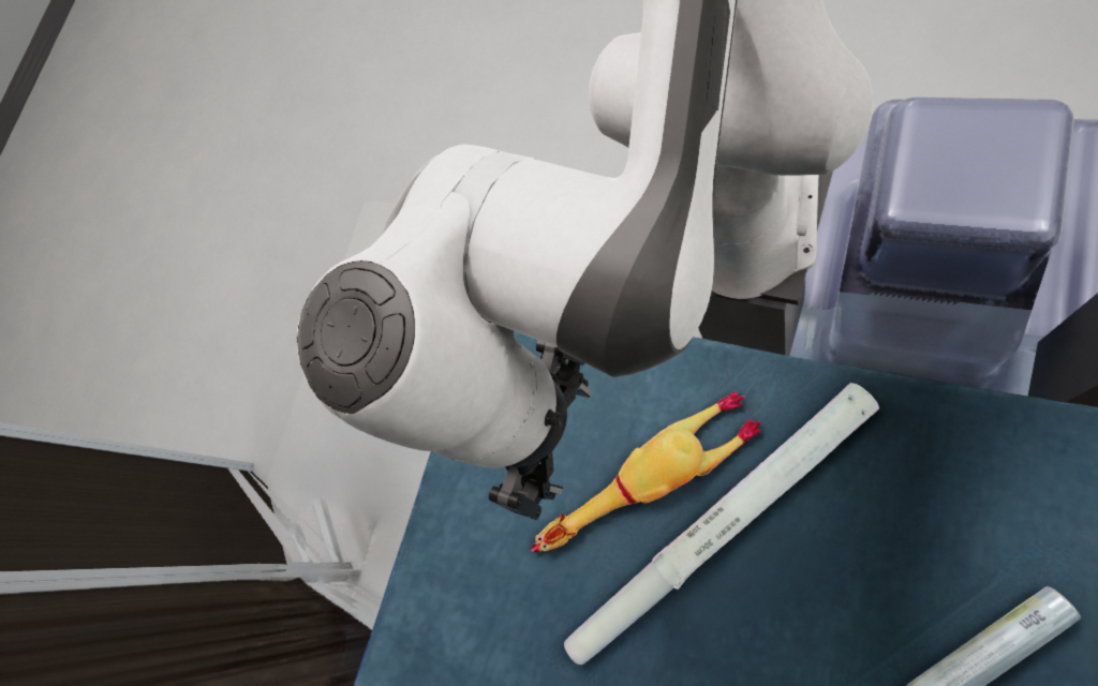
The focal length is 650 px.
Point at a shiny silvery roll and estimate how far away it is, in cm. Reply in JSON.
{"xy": [1051, 622], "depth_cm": 65.6}
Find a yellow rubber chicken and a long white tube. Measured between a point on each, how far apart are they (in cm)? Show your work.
Yellow rubber chicken: pixel (643, 485), depth ≈ 81.7 cm
Long white tube: pixel (773, 467), depth ≈ 78.4 cm
Gap across the image ≈ 15.3 cm
Depth gap = 81.7 - 78.4 = 3.3 cm
Straight-line distance = sqrt(gap across the image^2 + depth gap^2) = sqrt(15.3^2 + 3.3^2) = 15.7 cm
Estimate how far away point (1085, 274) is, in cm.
106.1
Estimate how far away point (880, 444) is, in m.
0.786
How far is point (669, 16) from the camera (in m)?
0.292
